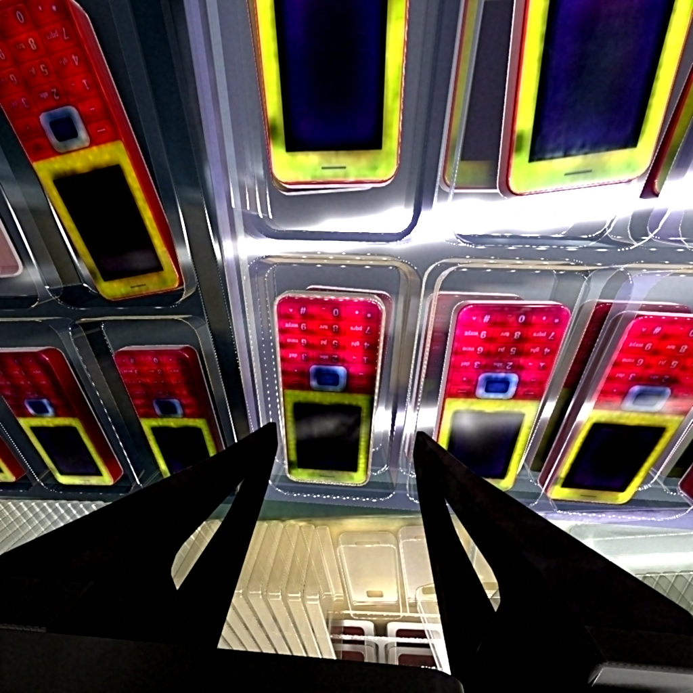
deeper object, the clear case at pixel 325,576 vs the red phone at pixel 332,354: clear case
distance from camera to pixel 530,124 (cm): 9.3
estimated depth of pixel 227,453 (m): 0.077
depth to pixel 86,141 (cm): 11.8
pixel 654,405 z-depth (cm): 13.2
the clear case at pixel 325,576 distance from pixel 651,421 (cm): 29.4
